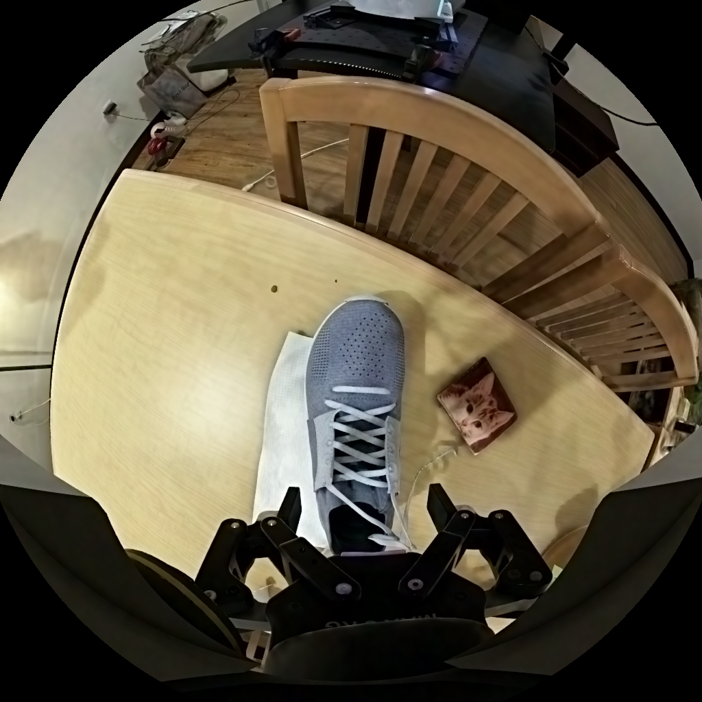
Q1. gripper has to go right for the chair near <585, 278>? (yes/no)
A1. yes

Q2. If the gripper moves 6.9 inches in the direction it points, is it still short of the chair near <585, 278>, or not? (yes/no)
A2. no

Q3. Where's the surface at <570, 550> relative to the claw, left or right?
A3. Right, no doubt.

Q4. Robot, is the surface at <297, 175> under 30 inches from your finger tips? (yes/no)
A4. yes

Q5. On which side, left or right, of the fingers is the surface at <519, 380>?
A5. Going by the photo, right.

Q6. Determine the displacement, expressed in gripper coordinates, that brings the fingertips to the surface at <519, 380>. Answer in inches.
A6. Move 8.2 inches right, 2.1 inches up and 4.8 inches forward.

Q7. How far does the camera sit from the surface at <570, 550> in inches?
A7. I'd estimate 9.0 inches.

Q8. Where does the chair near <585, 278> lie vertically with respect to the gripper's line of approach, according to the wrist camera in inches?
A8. Move 7.7 inches up.

